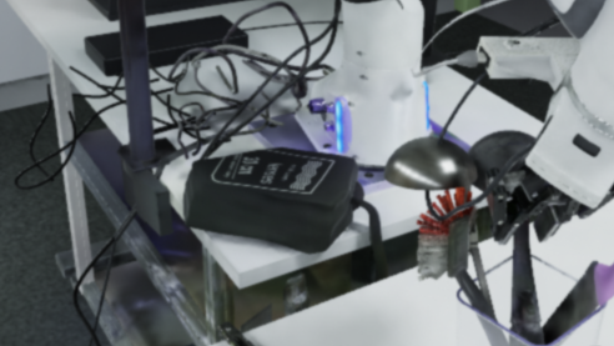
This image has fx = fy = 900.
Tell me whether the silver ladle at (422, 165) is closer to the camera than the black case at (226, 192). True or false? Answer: true
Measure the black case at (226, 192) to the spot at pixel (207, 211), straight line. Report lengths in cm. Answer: 4
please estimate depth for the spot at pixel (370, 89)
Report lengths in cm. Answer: 123
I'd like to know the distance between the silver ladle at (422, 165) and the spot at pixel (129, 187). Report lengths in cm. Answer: 67
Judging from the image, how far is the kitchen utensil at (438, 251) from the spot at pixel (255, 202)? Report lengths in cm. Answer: 37
